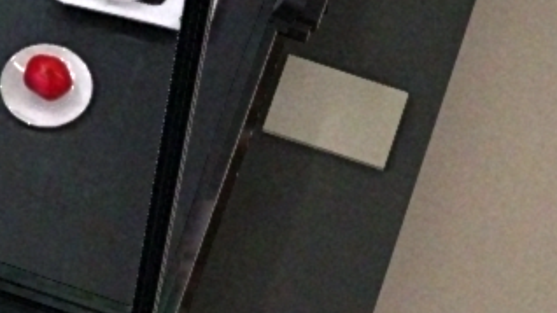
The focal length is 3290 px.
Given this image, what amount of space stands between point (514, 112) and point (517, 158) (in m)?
0.07

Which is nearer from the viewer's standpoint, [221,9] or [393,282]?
[221,9]

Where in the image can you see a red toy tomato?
(44, 67)

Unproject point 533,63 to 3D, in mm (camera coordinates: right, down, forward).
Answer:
(348, -127, 4510)

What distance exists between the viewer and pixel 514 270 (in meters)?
4.37

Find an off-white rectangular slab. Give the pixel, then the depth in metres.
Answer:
(365,132), 3.720 metres

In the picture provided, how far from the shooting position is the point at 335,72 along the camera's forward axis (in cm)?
374.9

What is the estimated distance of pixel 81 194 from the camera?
351.4 cm

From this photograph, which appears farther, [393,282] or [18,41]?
[393,282]

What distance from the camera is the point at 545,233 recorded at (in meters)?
4.40

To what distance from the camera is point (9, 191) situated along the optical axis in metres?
3.51

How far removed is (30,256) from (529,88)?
1.20m

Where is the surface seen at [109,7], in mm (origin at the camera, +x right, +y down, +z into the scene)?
(-184, -162, 3578)

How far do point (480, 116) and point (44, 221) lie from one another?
1.11 m

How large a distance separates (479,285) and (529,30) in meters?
0.40

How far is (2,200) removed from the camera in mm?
3501

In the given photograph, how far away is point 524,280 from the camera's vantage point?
4366 mm

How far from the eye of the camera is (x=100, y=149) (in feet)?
11.61
